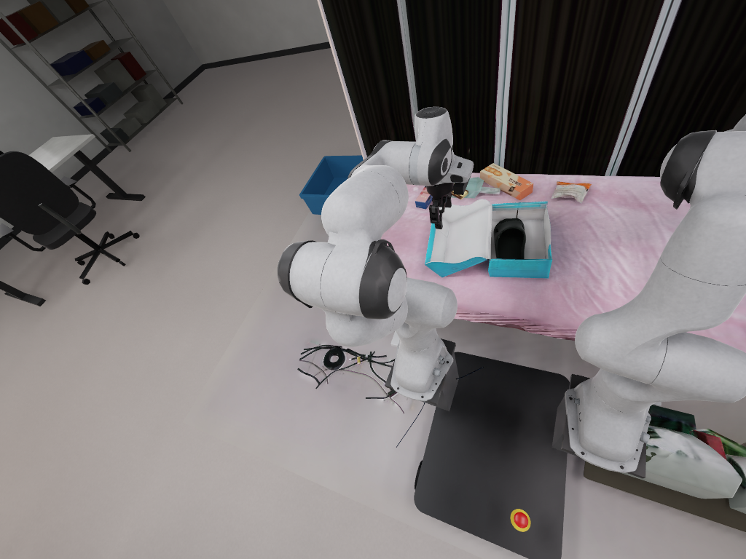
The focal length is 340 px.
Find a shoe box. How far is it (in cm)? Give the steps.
Pixel: (463, 244)
Endpoints: (429, 237), (550, 239)
Apparent size = sqrt((550 - 429)**2 + (239 - 237)**2) = 121 px
Physical size ~ 42.9 cm
Depth = focal length * physical size / apparent size = 340 * 42.9 / 121 = 120.5 cm
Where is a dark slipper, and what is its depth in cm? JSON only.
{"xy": [510, 235], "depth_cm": 126.5}
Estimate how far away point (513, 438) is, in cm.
138.8
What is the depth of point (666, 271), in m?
0.521
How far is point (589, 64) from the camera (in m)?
1.286
